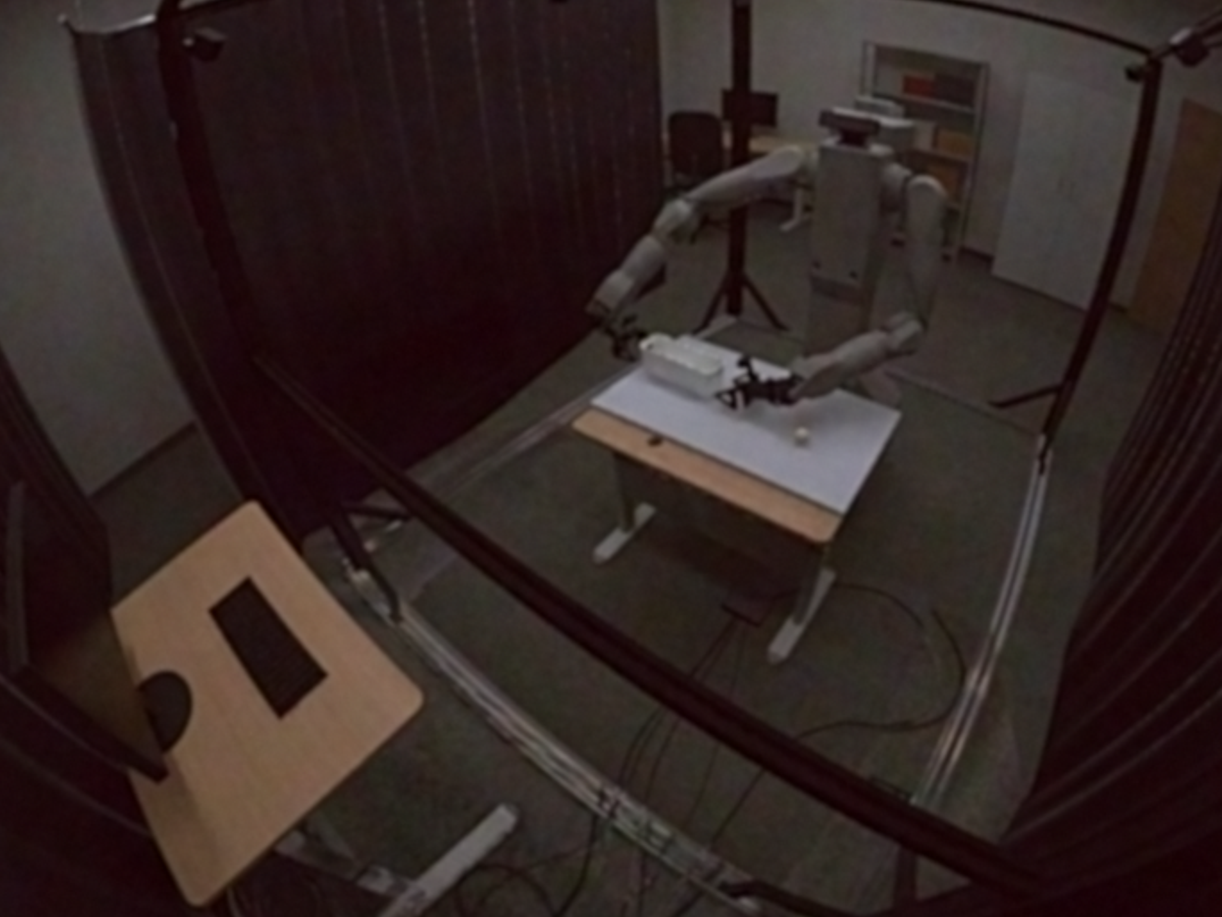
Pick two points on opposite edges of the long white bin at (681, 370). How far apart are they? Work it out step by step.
Physical size ~ 27.2 cm
Opposite edges: (641, 349), (721, 381)
Apparent size = sqrt((721 - 641)**2 + (381 - 349)**2) = 86 px
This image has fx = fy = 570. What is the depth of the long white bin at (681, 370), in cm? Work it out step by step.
Depth = focal length * physical size / apparent size = 570 * 27.2 / 86 = 180.3 cm
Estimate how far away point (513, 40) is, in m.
1.942
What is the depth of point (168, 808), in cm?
61.7
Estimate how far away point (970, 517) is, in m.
2.070
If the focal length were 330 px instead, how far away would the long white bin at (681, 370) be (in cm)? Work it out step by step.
Depth = focal length * physical size / apparent size = 330 * 27.2 / 86 = 104.4 cm
